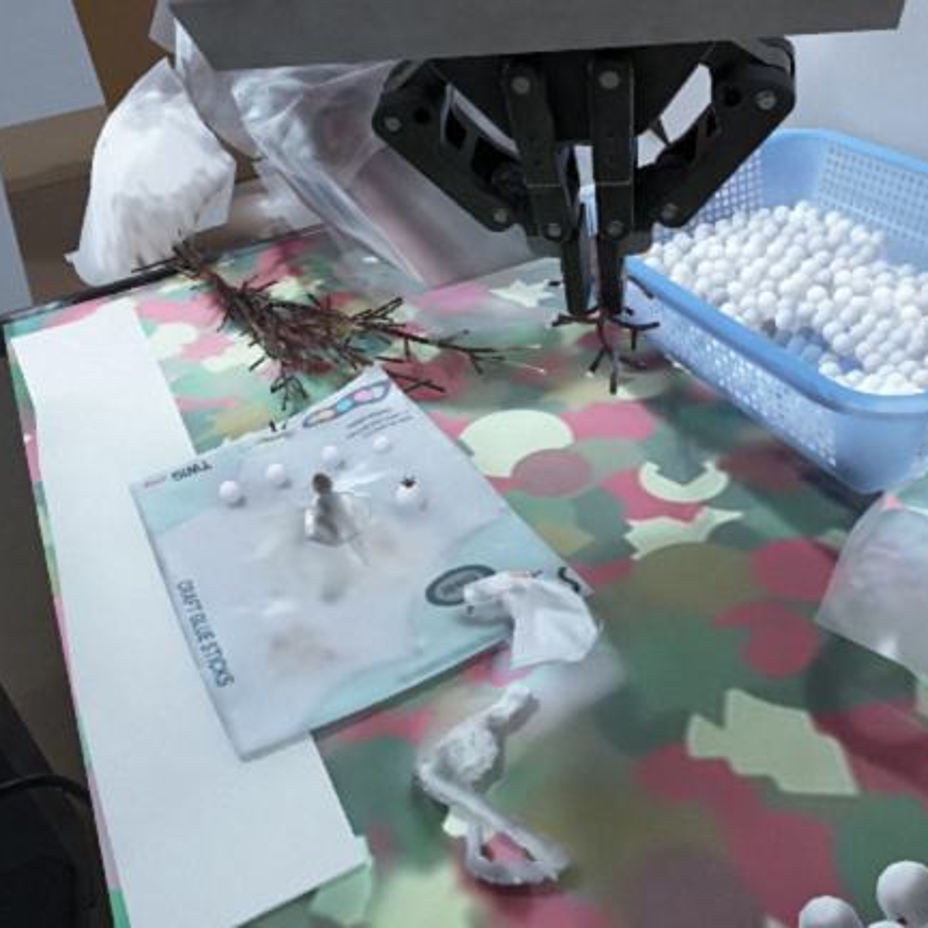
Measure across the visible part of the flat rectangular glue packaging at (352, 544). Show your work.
True size: about 14.7 cm
Endpoints: (180, 627), (487, 479)
Size in pixels = sqrt((487 - 180)^2 + (627 - 479)^2) = 341 px
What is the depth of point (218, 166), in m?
0.701
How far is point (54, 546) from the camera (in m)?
0.449
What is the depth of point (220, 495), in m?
0.454
